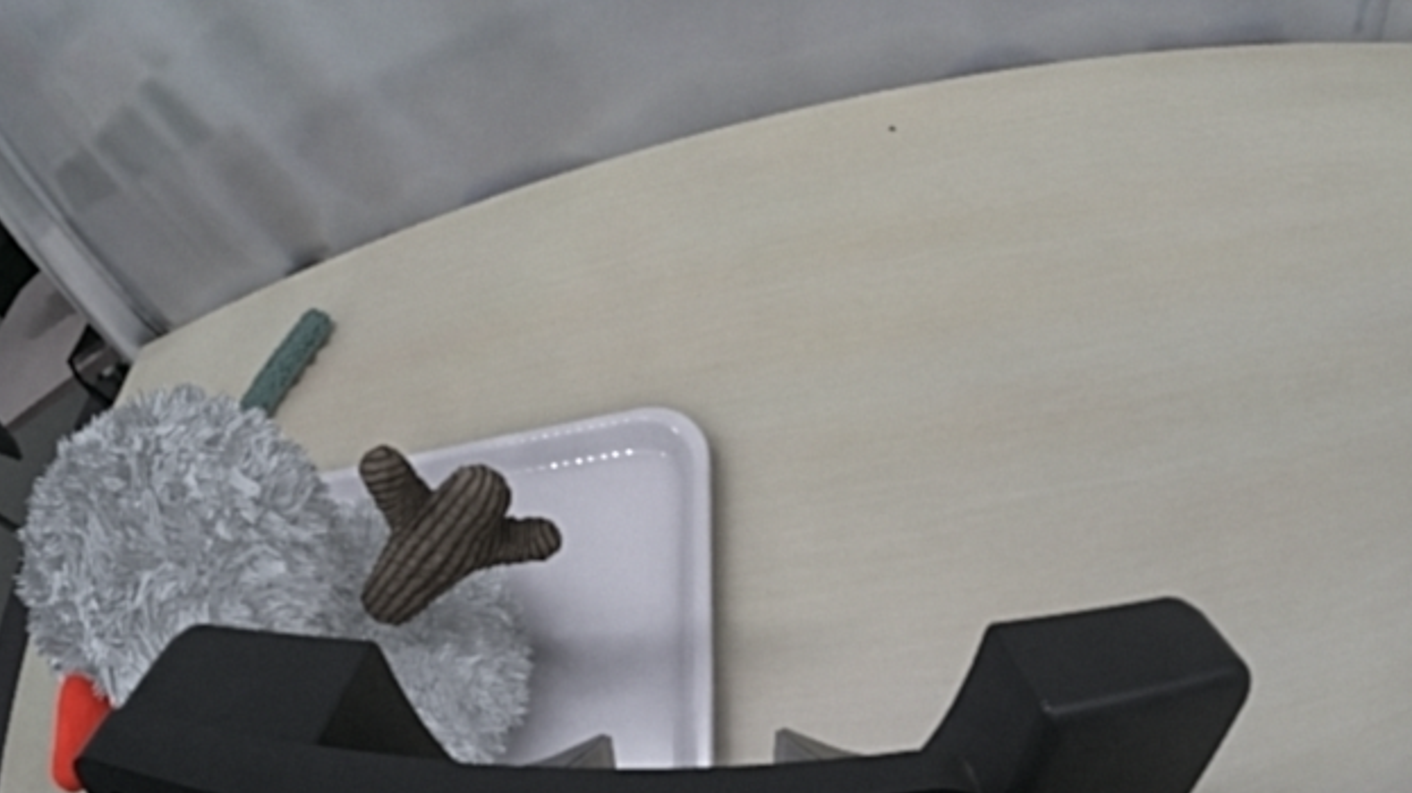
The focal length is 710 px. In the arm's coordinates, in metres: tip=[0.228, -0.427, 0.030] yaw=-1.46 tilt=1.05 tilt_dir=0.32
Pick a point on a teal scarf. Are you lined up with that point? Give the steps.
Teal scarf: at (257, 395)
Where the gripper would land if it went straight down: (785, 776)
Offset right in the picture ≈ -0.339 m
Offset up in the picture ≈ 0.236 m
Picture right, in the arm's axes = (cos(yaw), sin(yaw)) = (cos(-1.46), sin(-1.46)) = (0.111, -0.994)
Picture up, in the arm's axes = (-sin(yaw), cos(yaw)) = (0.994, 0.111)
Move = offset right * picture right + offset up * picture up = -0.339 * (0.111, -0.994) + 0.236 * (0.994, 0.111) = (0.197, 0.363) m
New position = tip + move = (0.228, -0.427) + (0.197, 0.363) = (0.425, -0.064) m
Distance to move = sqrt(0.197^2 + 0.363^2) = 0.413 m
Lined up (within 0.02 m)? 0.413 >= 0.02, so no
